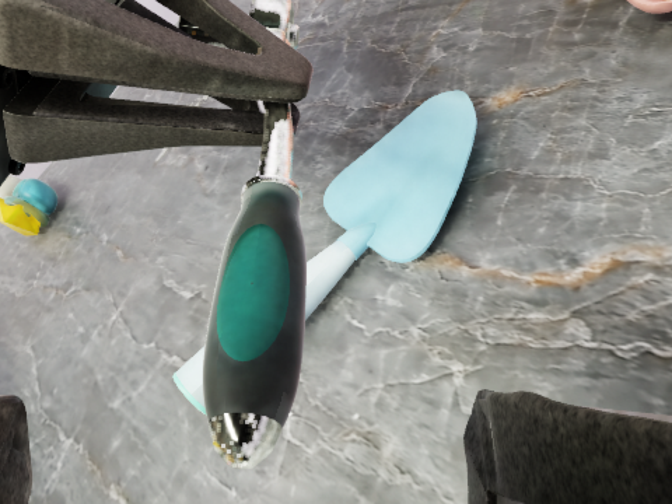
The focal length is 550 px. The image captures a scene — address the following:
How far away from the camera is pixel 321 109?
368mm

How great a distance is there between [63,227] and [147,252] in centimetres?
12.9

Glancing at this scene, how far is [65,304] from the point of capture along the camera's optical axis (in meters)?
0.394

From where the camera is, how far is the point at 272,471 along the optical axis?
24.2 cm

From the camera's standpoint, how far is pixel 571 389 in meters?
0.202

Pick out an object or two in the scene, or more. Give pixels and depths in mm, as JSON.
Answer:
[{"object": "light blue utensil", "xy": [381, 186], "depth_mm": 289}]

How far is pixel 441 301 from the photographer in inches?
9.71

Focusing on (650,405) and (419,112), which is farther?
(419,112)

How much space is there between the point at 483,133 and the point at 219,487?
215 mm

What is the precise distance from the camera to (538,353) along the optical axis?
0.704ft

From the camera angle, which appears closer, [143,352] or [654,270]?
[654,270]

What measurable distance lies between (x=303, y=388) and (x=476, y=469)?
0.654 ft

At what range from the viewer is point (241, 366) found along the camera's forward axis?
102mm

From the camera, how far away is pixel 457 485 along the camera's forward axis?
0.667ft

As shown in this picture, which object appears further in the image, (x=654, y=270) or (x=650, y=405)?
(x=654, y=270)

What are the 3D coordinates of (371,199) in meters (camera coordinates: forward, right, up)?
(0.289, 0.018, 0.027)

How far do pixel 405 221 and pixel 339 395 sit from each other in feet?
0.290

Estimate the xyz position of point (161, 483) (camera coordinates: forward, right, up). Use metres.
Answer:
(0.267, -0.085, -0.113)
